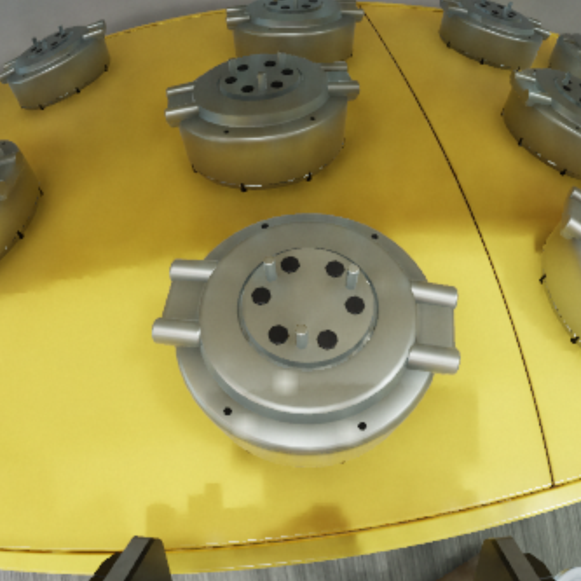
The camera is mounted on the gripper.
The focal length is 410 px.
Distance of the round metal housing @ (325, 328) relative to point (519, 459)? Measure in m. Roughly is fine. Number only. 0.10
Which is the more faraway one, point (264, 161) or the round metal housing @ (325, 328)? point (264, 161)
Give me the direct distance from point (524, 114) to point (264, 161). Measure in m. Roughly is fine. Number only. 0.18
Depth reading at point (574, 449)? Measure in m. Roughly is fine. Number only. 0.14
Need depth of point (524, 114) from the camera. Measure in m. Roughly is fine. Number only. 0.23
Checking: how far is point (215, 400) from point (362, 417)? Measure in m. Roughly is fine. Number only. 0.05
